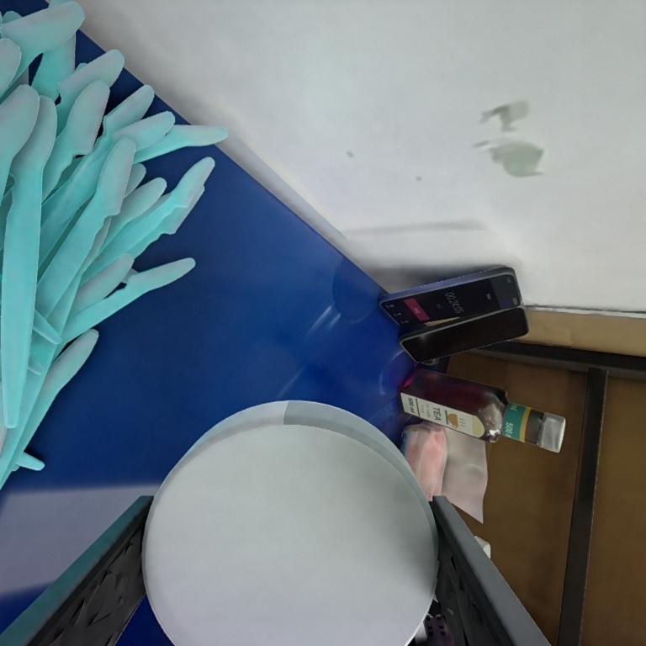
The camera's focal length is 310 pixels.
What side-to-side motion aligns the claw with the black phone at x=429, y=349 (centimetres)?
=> Right by 16.6 cm
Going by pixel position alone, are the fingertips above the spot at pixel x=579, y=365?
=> No
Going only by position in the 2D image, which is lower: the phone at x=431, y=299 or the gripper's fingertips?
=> The gripper's fingertips
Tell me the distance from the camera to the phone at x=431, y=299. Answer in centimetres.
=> 37.0 cm
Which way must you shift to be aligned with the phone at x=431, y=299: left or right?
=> Right
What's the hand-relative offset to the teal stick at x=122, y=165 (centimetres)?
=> Left by 9.9 cm, up by 14.4 cm and forward by 8.4 cm
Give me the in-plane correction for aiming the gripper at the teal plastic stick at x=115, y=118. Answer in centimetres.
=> Left by 10.2 cm and up by 16.9 cm
